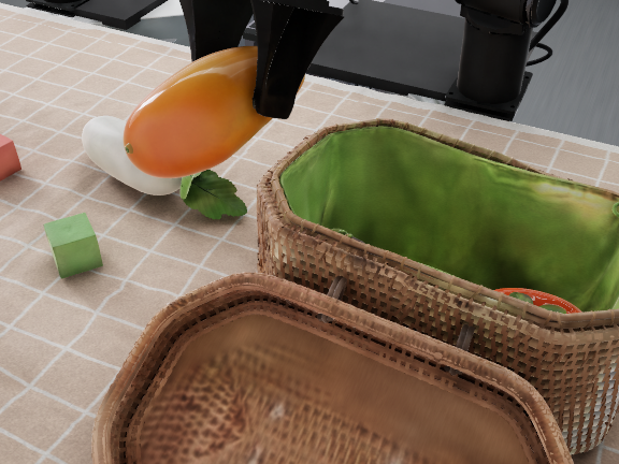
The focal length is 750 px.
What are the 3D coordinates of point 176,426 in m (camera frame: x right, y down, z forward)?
(-0.081, 0.119, 0.461)

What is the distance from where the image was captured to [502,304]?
1.382 ft

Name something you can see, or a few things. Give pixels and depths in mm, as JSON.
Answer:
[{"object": "mango", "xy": [197, 103], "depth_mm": 430}, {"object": "green block", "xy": [77, 237], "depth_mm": 602}]

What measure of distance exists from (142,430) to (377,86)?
542 millimetres

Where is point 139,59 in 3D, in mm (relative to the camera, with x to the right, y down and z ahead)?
(-205, -207, 911)

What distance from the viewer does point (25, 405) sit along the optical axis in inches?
20.37

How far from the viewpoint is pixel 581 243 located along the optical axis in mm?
531

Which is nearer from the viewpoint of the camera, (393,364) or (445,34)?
(393,364)

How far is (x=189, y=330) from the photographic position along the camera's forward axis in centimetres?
49.1

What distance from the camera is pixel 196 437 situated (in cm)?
45.5

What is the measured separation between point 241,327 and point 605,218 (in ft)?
0.849

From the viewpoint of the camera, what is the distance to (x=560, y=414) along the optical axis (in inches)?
17.73

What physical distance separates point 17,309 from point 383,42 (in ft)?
1.862

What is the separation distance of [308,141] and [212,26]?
0.107 metres

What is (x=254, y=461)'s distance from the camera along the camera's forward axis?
438 millimetres

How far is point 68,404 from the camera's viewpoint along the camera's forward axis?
51.9cm

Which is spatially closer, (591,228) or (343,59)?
(591,228)

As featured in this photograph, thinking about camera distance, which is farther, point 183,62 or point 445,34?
point 445,34
